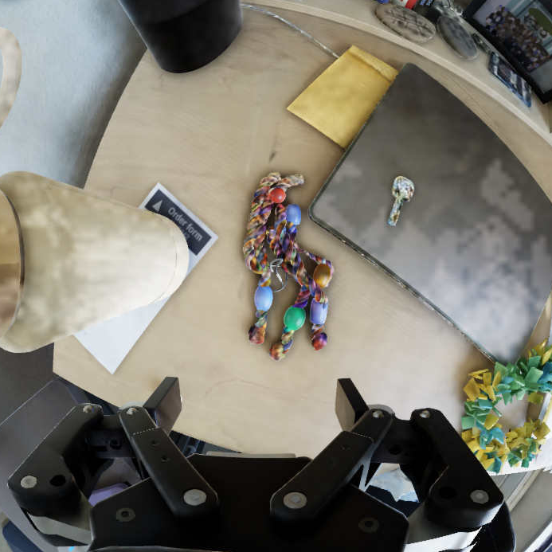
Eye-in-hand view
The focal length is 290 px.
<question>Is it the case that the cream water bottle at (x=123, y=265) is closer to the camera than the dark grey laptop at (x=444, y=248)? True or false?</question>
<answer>True.</answer>
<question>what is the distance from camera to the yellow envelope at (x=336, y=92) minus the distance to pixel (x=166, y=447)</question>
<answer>197mm.</answer>
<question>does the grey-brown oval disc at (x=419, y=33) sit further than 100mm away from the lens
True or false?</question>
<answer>True.</answer>
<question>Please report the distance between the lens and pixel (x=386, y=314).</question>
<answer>293mm.</answer>
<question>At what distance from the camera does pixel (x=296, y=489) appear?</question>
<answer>58mm.</answer>
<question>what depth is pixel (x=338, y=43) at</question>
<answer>269mm.</answer>
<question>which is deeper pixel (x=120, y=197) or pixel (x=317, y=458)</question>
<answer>Pixel (x=120, y=197).</answer>
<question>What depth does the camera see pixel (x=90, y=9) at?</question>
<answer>205mm.</answer>
